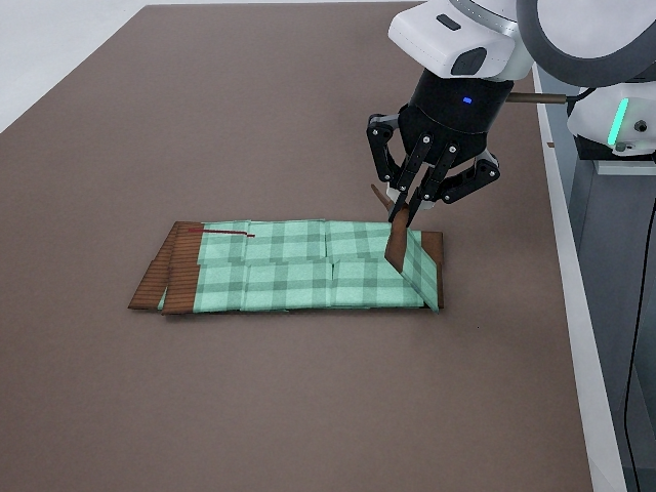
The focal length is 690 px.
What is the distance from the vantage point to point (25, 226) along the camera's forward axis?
0.847 metres

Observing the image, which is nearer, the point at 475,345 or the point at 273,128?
the point at 475,345

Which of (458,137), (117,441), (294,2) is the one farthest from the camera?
(294,2)

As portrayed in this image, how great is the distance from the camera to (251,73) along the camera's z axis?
46.19 inches

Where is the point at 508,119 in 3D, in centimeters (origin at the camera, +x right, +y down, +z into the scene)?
(25.7, -18.0, 98.3)

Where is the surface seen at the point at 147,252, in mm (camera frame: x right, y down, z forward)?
(-206, 8, 787)

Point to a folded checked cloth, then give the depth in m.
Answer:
(315, 252), 0.750 m

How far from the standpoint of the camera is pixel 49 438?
1.923 ft

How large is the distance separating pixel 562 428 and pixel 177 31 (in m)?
1.097

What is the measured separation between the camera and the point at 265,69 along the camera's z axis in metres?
1.183

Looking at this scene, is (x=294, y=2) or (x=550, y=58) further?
(x=294, y=2)

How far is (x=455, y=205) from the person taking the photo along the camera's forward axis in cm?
82.1

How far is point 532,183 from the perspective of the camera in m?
0.847

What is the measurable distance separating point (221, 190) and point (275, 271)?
0.651 ft

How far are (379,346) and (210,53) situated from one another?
798 millimetres

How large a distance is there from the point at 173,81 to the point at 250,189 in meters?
0.388

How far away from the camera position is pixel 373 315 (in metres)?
0.680

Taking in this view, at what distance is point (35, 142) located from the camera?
1021 millimetres
